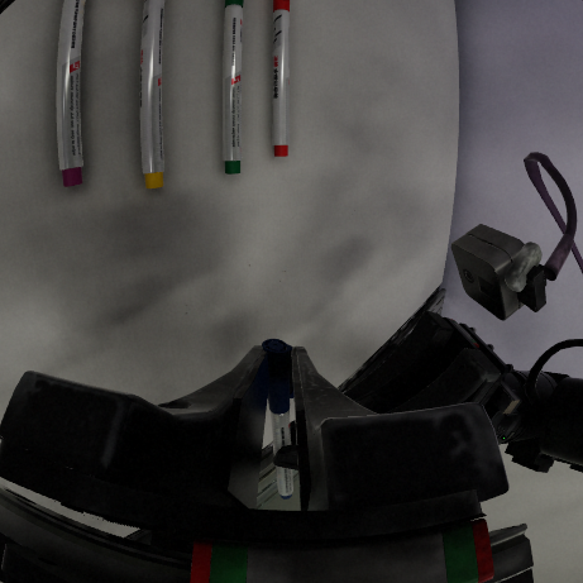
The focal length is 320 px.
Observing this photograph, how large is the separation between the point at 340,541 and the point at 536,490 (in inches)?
49.78

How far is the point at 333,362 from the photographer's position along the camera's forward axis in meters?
0.35

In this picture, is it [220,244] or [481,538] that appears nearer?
[481,538]

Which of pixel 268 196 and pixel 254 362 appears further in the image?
pixel 268 196

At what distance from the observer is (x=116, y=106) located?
114mm

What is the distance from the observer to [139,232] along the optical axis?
0.480 ft

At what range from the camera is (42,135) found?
94 millimetres

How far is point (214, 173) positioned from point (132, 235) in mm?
58

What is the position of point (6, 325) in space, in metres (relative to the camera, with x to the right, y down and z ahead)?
(-0.128, 0.020, 0.105)

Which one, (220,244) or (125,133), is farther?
(220,244)

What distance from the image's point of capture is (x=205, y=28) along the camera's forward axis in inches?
5.00

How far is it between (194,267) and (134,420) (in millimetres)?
150

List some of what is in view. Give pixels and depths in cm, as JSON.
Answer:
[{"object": "white pen", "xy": [154, 46], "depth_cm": 10.5}]

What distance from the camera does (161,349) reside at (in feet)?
0.58

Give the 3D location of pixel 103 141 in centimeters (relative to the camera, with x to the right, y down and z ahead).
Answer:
(-8.6, -6.5, 11.6)

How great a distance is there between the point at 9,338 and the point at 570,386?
313 millimetres

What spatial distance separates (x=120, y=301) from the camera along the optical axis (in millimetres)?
149

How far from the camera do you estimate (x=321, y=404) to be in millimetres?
79
